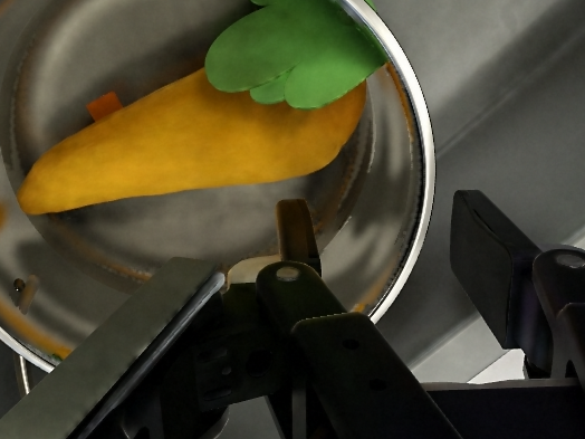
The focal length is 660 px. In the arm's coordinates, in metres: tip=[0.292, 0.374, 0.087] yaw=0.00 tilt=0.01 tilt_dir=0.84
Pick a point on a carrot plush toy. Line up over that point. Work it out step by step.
Carrot plush toy: pixel (253, 82)
Spot straight below the gripper: (341, 154)
Offset right in the image ≈ -0.029 m
Offset up in the image ≈ 0.036 m
Image right, in the arm's axes = (cos(yaw), sin(yaw)) = (cos(0.00), sin(0.00)) = (1.000, 0.000)
Image up, in the arm's axes = (-sin(yaw), cos(yaw)) = (0.000, 1.000)
Move = offset right · image right + offset up · image up = -0.029 · (1.000, 0.000) + 0.036 · (0.000, 1.000) = (-0.029, 0.036) m
Goal = tip + move = (0.292, 0.374) + (-0.029, 0.036) = (0.263, 0.410) m
Distance to move = √((-0.029)² + 0.036²) = 0.046 m
Already lined up (within 0.02 m)? 0.046 ≥ 0.02, so no
